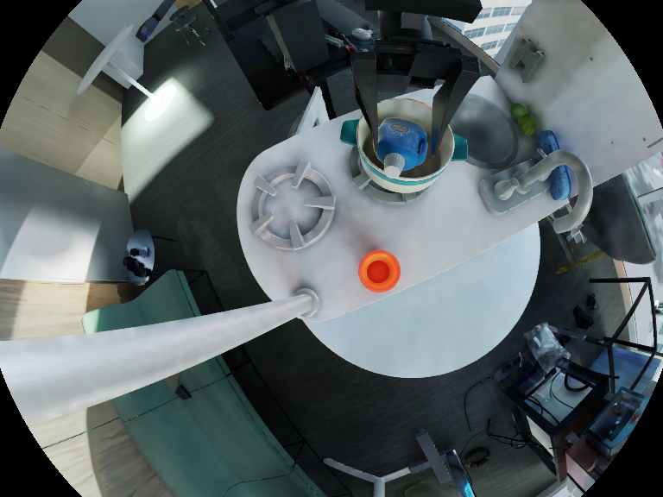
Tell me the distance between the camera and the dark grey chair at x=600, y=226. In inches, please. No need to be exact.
28 inches

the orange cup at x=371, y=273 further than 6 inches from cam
yes

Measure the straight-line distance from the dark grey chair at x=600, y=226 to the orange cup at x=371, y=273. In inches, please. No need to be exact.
57 inches

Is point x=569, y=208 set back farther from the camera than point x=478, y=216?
yes

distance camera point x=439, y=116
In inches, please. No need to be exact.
9 inches

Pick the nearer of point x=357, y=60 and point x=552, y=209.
point x=357, y=60

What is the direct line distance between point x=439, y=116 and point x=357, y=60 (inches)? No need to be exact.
4 inches

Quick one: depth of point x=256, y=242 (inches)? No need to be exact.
15 inches

